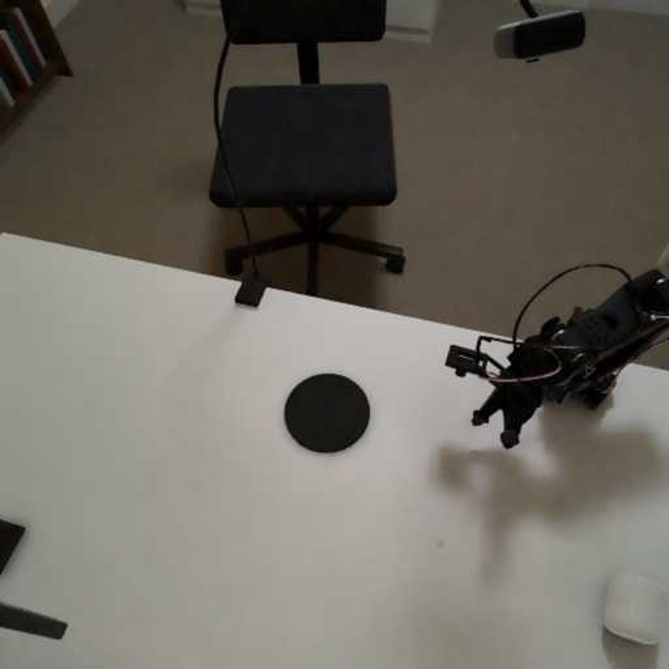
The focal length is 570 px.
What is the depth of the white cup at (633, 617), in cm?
61.5
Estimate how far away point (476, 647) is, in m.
0.647
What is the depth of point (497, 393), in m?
0.676
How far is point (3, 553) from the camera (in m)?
0.709
